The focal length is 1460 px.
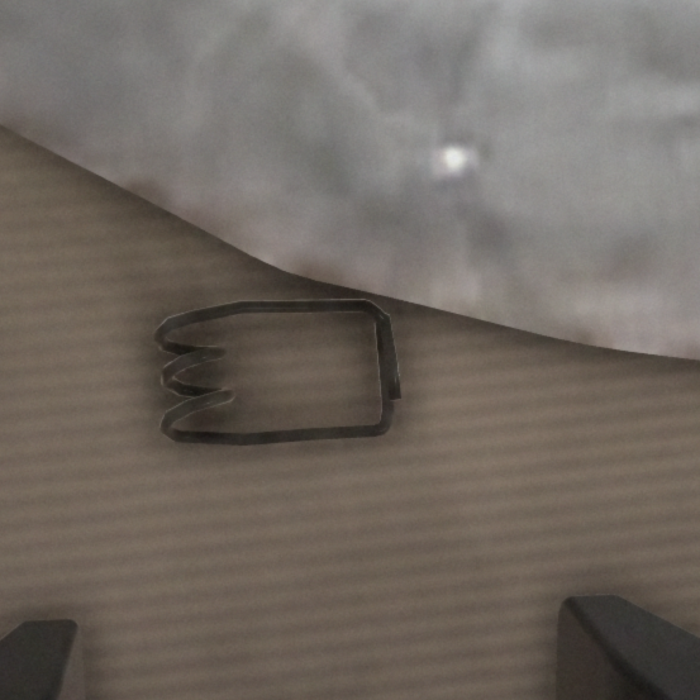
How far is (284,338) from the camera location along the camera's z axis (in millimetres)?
132

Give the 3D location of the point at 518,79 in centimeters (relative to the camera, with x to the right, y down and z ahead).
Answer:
(1.4, -2.2, 11.7)

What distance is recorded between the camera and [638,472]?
0.437 ft

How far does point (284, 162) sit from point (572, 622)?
4.0 cm

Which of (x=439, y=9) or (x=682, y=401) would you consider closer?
(x=439, y=9)

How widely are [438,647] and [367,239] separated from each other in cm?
3.7

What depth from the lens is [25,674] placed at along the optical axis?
0.307 ft

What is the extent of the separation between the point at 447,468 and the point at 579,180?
0.030 m

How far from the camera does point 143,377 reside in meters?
0.130

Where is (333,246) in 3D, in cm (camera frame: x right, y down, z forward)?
(-0.1, -0.8, 11.3)

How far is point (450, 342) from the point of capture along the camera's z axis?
0.438 feet

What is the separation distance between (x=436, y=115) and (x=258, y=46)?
1.7cm

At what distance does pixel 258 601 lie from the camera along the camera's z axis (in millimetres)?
128

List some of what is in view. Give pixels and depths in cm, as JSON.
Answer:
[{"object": "metal spring", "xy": [391, 386], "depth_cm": 12.9}]

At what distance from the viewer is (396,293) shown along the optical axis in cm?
11.5

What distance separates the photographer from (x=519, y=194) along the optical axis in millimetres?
119
